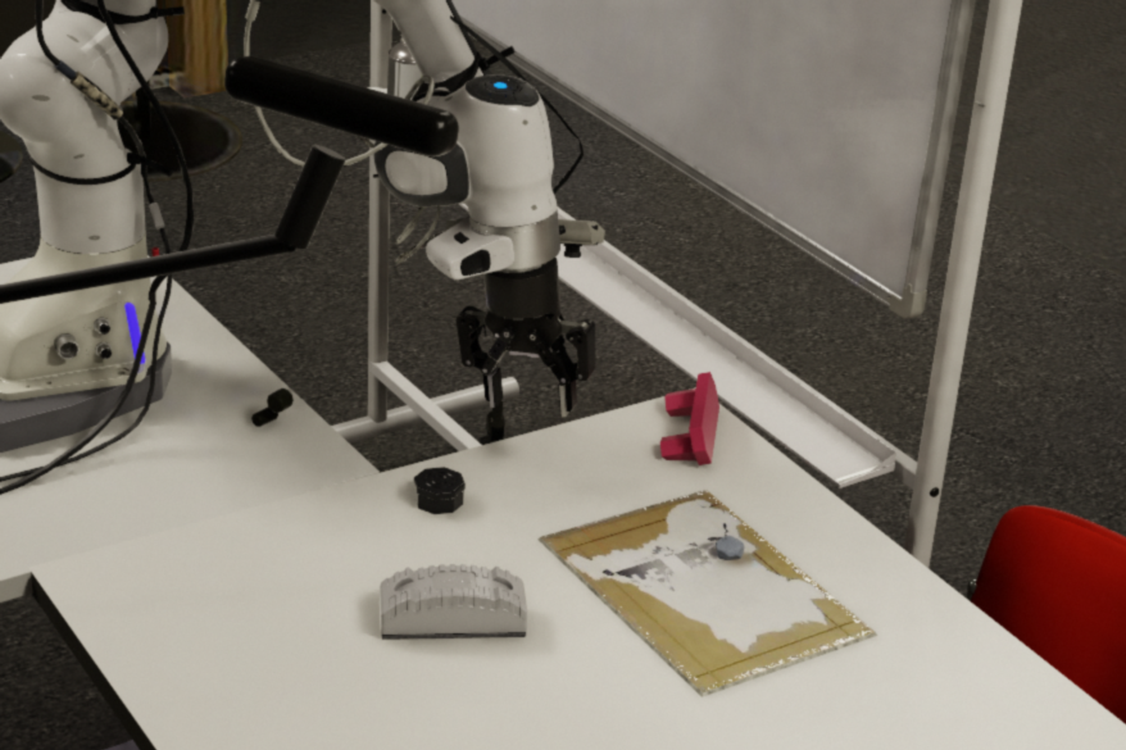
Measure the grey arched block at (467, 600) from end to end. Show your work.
True size: about 13.8 cm
Edges: (379, 602), (525, 600)
Size in the image = sqrt((525 - 379)^2 + (602 - 600)^2) = 146 px
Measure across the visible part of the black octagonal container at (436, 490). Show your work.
True size: about 5.1 cm
Edges: (414, 490), (463, 490)
Size in the image = 463 - 414 = 49 px
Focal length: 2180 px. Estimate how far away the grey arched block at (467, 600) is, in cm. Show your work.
Depth = focal length * true size / size in the image = 2180 * 13.8 / 146 = 206.1 cm
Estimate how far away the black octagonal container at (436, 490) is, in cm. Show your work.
Depth = focal length * true size / size in the image = 2180 * 5.1 / 49 = 226.9 cm
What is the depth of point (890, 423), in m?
4.00
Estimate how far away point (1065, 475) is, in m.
3.89
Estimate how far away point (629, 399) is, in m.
4.00
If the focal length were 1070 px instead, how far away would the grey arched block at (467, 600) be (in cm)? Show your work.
Depth = focal length * true size / size in the image = 1070 * 13.8 / 146 = 101.1 cm
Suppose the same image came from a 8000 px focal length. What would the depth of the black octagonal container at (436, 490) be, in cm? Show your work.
Depth = focal length * true size / size in the image = 8000 * 5.1 / 49 = 832.7 cm
